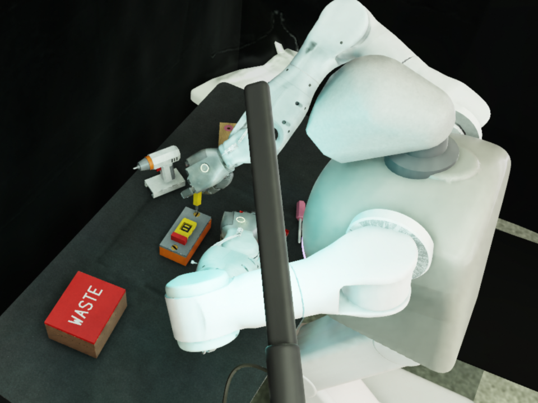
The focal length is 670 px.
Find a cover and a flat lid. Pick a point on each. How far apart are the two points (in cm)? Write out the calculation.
Cover: pixel (176, 237), depth ~ 163.7 cm
Flat lid: pixel (84, 301), depth ~ 150.2 cm
Difference across the image ~ 24.7 cm
Depth difference = 163.7 - 150.2 = 13.5 cm
Straight-line distance = sqrt(difference across the image**2 + depth difference**2) = sqrt(24.7**2 + 13.5**2) = 28.1 cm
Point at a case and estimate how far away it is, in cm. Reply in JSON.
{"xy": [175, 256], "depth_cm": 164.8}
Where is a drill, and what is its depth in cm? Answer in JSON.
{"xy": [167, 170], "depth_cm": 176.6}
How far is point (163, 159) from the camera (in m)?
1.720
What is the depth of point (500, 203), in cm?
123.4
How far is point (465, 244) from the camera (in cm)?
106.3
